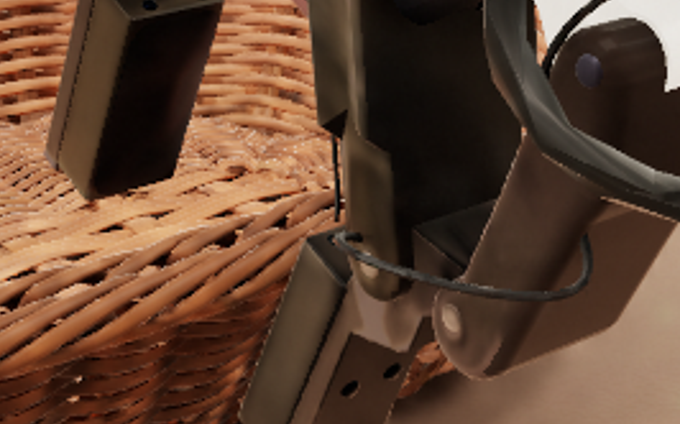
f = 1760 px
I'd like the distance from the camera to point (635,154).

approx. 21.9 centimetres

Guess how far point (671,139) is from the lens.

approx. 22.3 centimetres

From the camera's point of view, which is nearer: point (226,195) or point (65,422)?

point (65,422)

Point (486,346) is how far from point (65,422)?

approx. 11.5 centimetres

What distance is point (625,279) from the camera at?

approx. 24.7 centimetres

